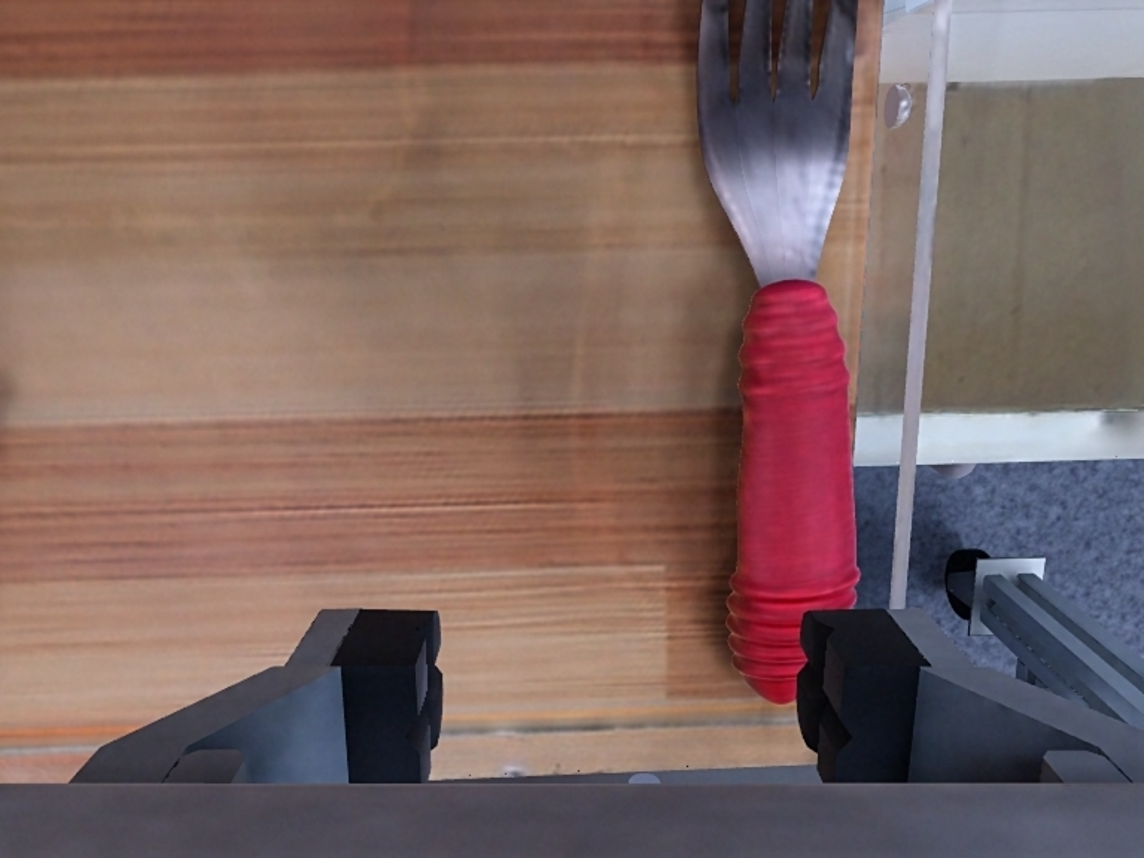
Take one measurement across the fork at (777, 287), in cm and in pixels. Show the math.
Physical size: about 11.4 cm
Endpoints: (776, 56), (780, 704)
Size in pixels = sqrt((780 - 776)^2 + (704 - 56)^2) = 648 px
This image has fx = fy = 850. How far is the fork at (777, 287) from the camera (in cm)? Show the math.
Depth = focal length * physical size / size in pixels = 850 * 11.4 / 648 = 15.0 cm
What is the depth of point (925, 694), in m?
0.09
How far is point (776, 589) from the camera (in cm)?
14.7
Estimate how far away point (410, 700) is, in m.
0.10
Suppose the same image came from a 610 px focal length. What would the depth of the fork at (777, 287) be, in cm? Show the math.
Depth = focal length * physical size / size in pixels = 610 * 11.4 / 648 = 10.7 cm
